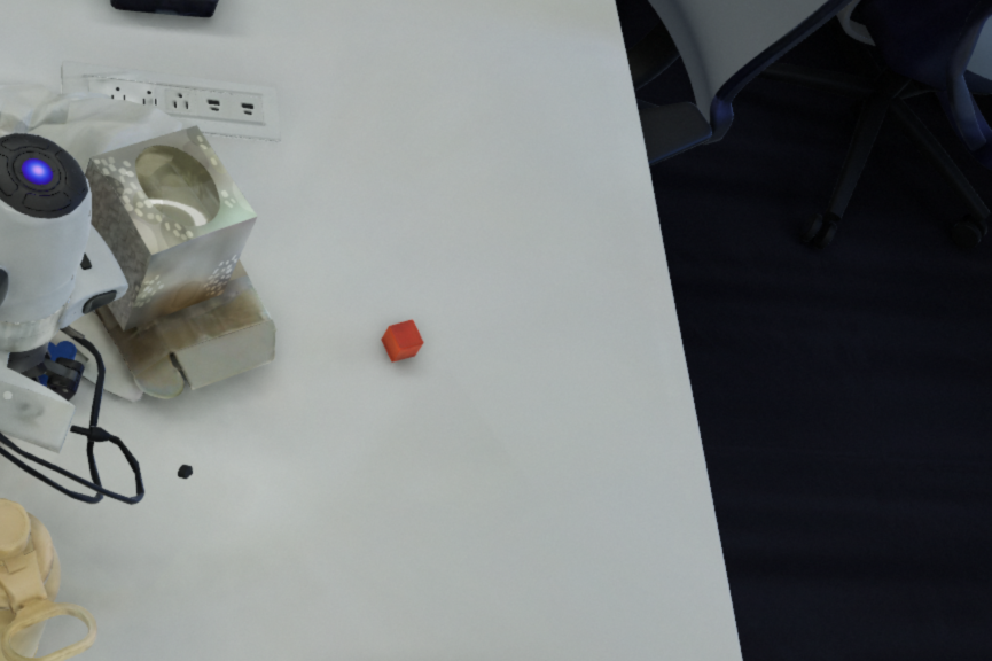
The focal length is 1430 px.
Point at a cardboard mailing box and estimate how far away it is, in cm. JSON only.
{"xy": [242, 344], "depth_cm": 137.8}
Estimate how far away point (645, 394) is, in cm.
157.0
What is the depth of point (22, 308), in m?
1.022
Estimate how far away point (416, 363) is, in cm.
148.9
